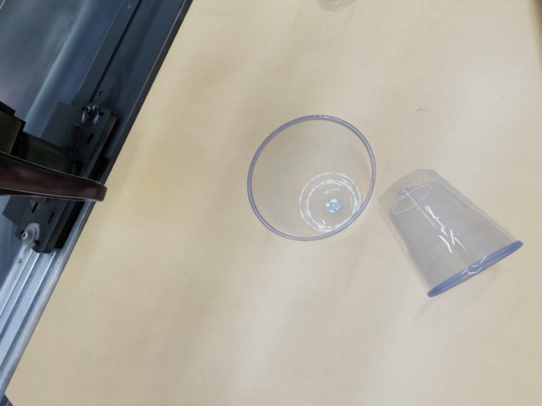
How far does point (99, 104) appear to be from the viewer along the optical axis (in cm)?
42.9

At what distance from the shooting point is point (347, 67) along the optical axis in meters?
0.300

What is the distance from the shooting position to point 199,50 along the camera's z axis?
0.390 m

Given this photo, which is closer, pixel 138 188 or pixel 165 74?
pixel 138 188

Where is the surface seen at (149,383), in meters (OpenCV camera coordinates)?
(-0.120, 0.178, 0.299)

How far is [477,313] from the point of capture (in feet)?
0.696

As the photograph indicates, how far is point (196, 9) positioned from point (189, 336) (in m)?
0.412

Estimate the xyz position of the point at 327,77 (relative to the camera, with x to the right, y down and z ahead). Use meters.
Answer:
(0.058, -0.127, 0.306)

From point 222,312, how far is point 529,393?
231mm

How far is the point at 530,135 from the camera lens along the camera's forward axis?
22.6 cm

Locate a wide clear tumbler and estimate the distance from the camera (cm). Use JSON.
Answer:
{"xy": [318, 173], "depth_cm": 26.4}

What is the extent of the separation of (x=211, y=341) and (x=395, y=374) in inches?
6.29

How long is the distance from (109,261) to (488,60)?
430 millimetres

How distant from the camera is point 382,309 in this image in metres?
0.236

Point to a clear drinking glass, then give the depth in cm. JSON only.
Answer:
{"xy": [426, 224], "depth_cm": 19.0}

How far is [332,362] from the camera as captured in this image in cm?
24.0

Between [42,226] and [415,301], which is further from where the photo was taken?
[42,226]

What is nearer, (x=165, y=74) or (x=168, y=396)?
(x=168, y=396)

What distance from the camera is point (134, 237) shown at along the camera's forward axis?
1.160ft
